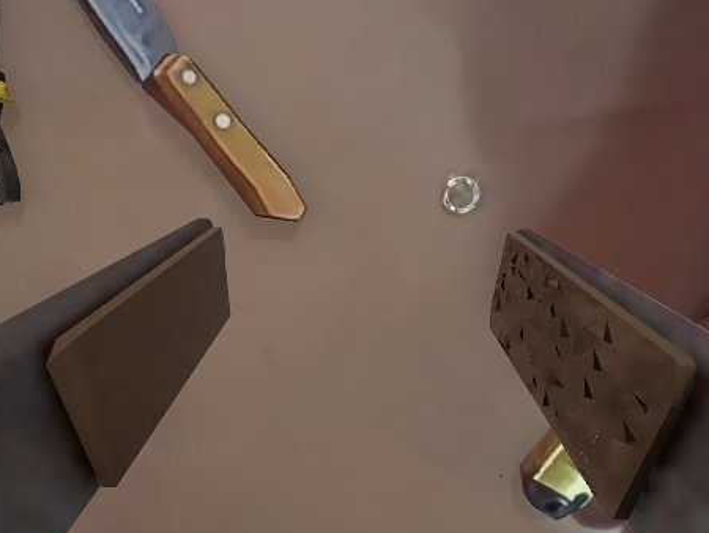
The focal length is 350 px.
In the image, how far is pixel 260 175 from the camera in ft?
0.659

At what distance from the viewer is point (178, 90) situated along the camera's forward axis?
0.630 feet

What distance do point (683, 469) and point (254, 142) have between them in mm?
205

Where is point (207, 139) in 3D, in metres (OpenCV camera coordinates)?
(-0.086, -0.074, 0.197)

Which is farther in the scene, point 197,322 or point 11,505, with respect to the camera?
point 197,322

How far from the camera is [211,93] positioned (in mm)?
192

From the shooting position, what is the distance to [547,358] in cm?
6.5

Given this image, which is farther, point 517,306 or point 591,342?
point 517,306

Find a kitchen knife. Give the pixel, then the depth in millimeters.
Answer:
[224,136], 197 millimeters

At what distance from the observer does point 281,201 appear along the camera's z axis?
20.4cm

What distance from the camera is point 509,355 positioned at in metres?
0.080

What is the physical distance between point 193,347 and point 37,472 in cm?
3.2

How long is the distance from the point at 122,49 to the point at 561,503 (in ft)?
1.280

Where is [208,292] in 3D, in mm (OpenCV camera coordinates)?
(-32, 5, 77)

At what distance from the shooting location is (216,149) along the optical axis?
19.8cm

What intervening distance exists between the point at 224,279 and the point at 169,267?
0.086ft

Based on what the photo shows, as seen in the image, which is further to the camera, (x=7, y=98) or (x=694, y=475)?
(x=7, y=98)

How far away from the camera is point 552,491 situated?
0.238 meters
